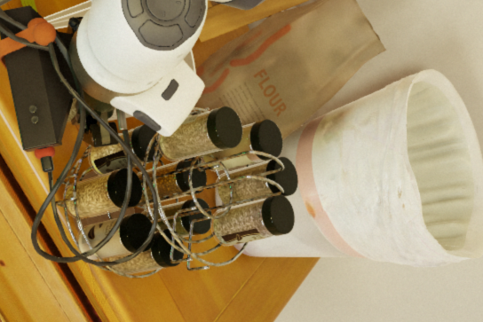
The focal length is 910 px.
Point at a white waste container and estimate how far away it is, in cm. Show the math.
Position in the image: (408, 236)
Edge pixels: (371, 94), (414, 266)
Apparent span = √((414 − 371)² + (266 − 94)²) = 177 px
Physical span ≈ 22.4 cm
Distance = focal length × physical span / apparent span = 910 × 22.4 / 177 = 115.2 cm
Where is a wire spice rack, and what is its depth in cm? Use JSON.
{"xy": [174, 232], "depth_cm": 95.3}
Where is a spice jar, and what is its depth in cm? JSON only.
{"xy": [91, 206], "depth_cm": 102.9}
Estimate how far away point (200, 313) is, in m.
1.24
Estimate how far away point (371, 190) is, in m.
1.08
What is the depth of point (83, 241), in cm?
104.8
